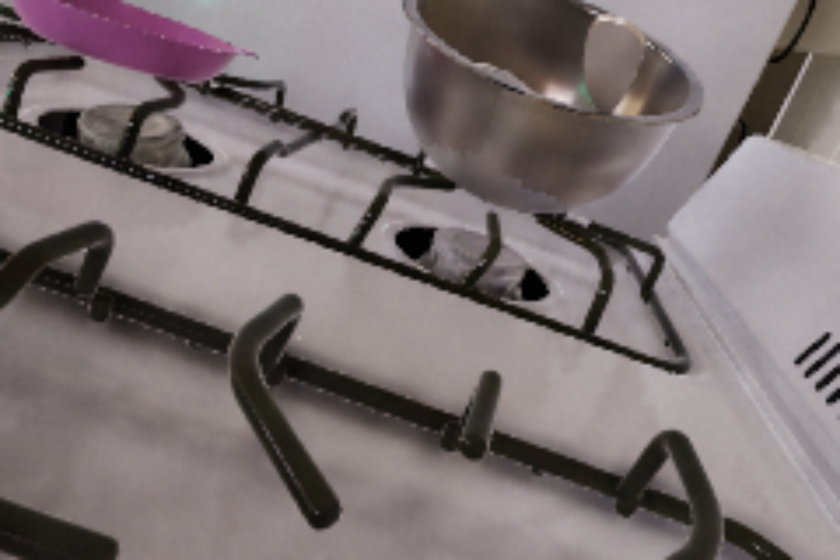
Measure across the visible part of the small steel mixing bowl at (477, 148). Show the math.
Actual span ≈ 14.0 cm
Edges: (406, 58), (660, 143)
Apparent span = √((660 - 406)² + (143 - 58)²) = 268 px
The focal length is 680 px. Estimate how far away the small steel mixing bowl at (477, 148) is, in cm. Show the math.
Depth = focal length · actual span / apparent span = 680 · 14.0 / 268 = 35.5 cm
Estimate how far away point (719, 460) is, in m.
0.245
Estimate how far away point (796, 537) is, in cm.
21.4
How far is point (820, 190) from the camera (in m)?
0.372
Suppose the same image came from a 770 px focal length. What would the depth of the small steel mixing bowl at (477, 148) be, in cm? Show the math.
Depth = focal length · actual span / apparent span = 770 · 14.0 / 268 = 40.2 cm
